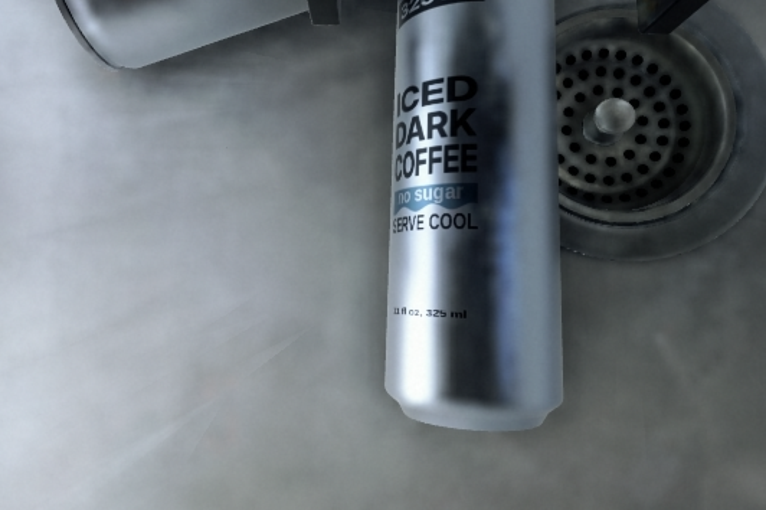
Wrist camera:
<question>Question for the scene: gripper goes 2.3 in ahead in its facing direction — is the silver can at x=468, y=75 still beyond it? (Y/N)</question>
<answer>N</answer>
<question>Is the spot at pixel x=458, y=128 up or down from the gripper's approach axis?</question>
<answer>down</answer>
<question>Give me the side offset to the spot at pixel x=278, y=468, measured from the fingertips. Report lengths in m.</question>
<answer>left: 0.065 m</answer>
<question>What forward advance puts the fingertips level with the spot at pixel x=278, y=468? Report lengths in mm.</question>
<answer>roughly 84 mm</answer>
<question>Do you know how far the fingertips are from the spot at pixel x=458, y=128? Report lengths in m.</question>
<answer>roughly 0.036 m</answer>
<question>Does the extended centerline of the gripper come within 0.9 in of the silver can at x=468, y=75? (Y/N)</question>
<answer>Y</answer>
